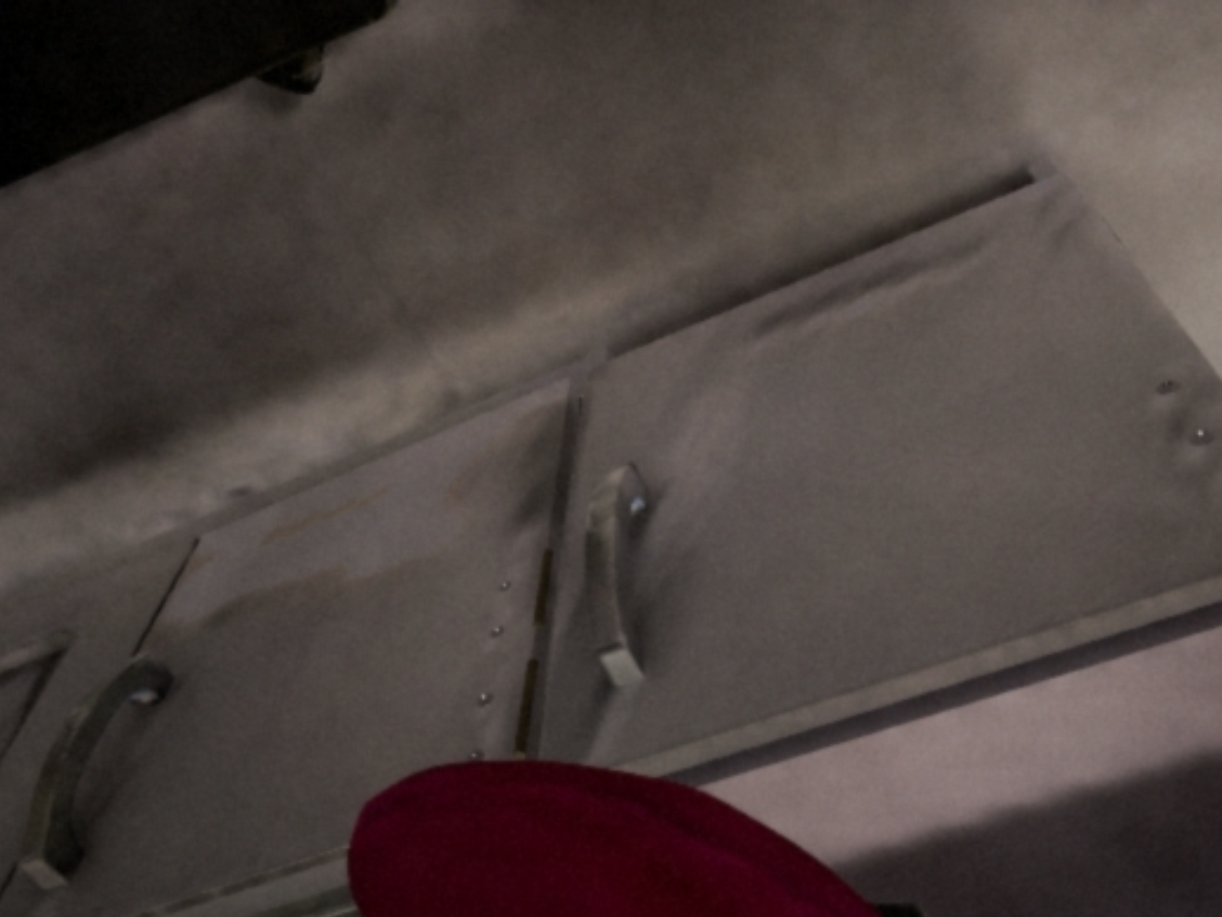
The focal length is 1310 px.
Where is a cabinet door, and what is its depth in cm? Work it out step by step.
Position in the image: (748, 544)
Opposite edges: (562, 567), (1212, 364)
Span in the image = sqrt((1212 - 562)**2 + (567 - 364)**2) = 681 px
Physical span ~ 25.1 cm
Depth = focal length * physical span / span in the image = 1310 * 25.1 / 681 = 48.3 cm
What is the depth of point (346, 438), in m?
0.747
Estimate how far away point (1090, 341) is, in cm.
48.9
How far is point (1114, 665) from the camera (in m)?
0.377
